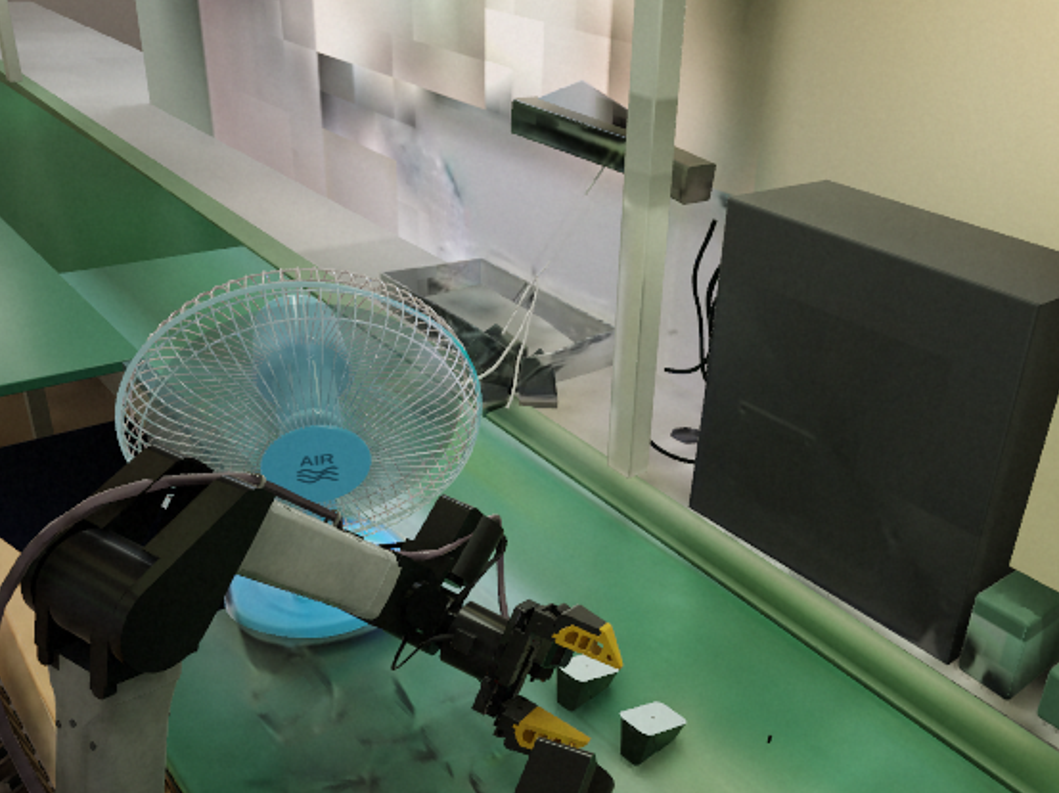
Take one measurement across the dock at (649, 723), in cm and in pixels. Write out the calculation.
True size ≈ 6.6 cm
Edges: (620, 746), (670, 708)
Size in pixels = √((670 − 620)² + (746 − 708)²) = 63 px
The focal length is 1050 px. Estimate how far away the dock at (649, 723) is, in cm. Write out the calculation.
Distance from the camera = focal length × true size / size in pixels = 1050 × 6.6 / 63 = 110.0 cm
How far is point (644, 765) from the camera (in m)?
1.045
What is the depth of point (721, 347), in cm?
132.5
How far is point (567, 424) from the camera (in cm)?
167.1
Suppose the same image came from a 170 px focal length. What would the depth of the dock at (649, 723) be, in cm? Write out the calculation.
Distance from the camera = focal length × true size / size in pixels = 170 × 6.6 / 63 = 17.8 cm
